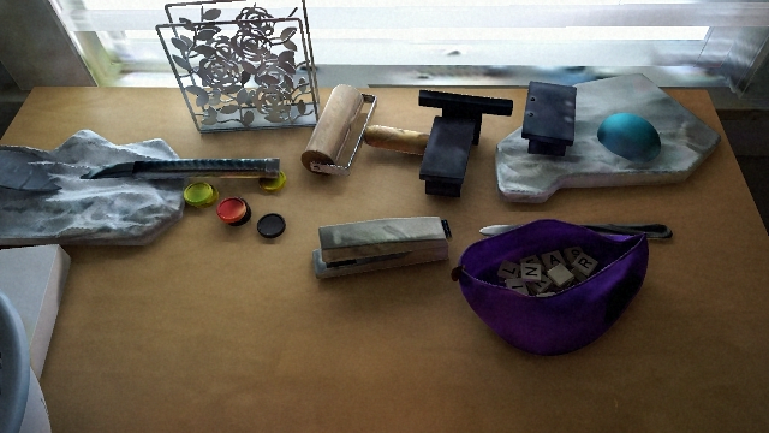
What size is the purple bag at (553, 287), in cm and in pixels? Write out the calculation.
Actual size ≈ 17.2 cm
Edges: (451, 273), (631, 299)
Size in the image = √((631 - 451)² + (299 - 273)²) = 182 px
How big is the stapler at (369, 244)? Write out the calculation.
Actual size ≈ 14.3 cm
Edges: (312, 253), (450, 232)
Size in the image = √((450 - 312)² + (253 - 232)²) = 140 px
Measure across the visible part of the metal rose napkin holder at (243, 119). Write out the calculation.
Actual size ≈ 16.1 cm
Edges: (171, 69), (313, 60)
Size in the image = √((313 - 171)² + (69 - 60)²) = 142 px
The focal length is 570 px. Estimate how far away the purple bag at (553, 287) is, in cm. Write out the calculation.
Distance from the camera = focal length × actual size / size in the image = 570 × 17.2 / 182 = 53.9 cm
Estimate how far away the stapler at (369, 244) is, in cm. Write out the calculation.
Distance from the camera = focal length × actual size / size in the image = 570 × 14.3 / 140 = 58.2 cm
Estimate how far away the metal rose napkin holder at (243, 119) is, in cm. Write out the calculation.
Distance from the camera = focal length × actual size / size in the image = 570 × 16.1 / 142 = 64.6 cm
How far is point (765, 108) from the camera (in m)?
0.76
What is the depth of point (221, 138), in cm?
70.4
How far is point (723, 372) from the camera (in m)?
0.50
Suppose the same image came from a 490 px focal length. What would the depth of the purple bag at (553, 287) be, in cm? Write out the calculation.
Distance from the camera = focal length × actual size / size in the image = 490 × 17.2 / 182 = 46.3 cm
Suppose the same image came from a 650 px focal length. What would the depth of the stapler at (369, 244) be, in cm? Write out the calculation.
Distance from the camera = focal length × actual size / size in the image = 650 × 14.3 / 140 = 66.4 cm
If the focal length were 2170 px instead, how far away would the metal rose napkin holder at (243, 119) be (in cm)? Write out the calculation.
Distance from the camera = focal length × actual size / size in the image = 2170 × 16.1 / 142 = 246.0 cm
